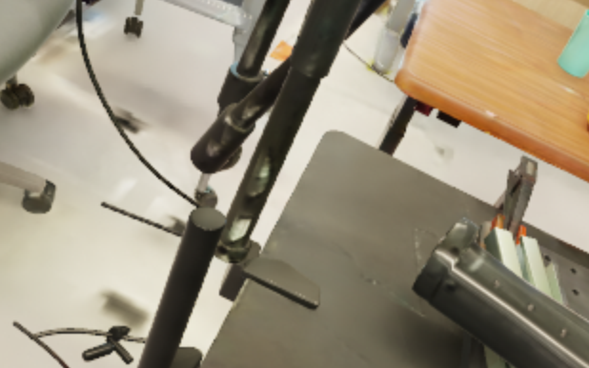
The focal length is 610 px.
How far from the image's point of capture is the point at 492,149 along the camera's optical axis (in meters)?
2.058

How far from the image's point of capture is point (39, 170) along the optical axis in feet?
4.478

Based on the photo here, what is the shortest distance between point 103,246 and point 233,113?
0.971m

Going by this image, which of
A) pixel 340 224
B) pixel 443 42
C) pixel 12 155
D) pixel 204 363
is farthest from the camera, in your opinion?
pixel 12 155

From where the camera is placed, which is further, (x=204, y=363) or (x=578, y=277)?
(x=578, y=277)

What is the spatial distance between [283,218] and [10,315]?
0.839m

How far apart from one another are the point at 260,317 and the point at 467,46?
433 mm

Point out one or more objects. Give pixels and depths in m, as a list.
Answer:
- dark grey cylinder [574,347]: 0.329 m
- turquoise cup [576,63]: 0.708 m

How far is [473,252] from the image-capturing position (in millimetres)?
359

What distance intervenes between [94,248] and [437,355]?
0.988m

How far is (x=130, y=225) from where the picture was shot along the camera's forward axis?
1.334 meters

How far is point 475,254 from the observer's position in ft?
1.176

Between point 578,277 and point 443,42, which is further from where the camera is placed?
point 443,42

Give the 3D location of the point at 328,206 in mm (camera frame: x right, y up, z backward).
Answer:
(28, -18, -485)

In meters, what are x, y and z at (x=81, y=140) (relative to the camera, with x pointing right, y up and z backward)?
(-0.499, 0.102, -1.471)

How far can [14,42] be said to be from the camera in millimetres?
847

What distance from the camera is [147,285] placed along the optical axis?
124.0 cm

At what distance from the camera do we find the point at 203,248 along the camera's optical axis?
0.257 metres
